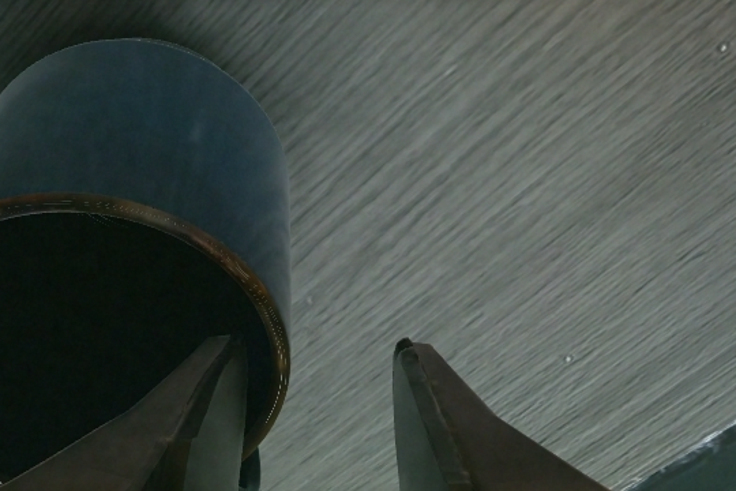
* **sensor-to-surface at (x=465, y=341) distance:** 10 in
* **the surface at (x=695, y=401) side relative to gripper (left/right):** right
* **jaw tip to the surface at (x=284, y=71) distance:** 3 in
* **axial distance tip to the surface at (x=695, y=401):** 2 in
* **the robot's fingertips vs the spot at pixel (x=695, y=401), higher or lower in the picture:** higher
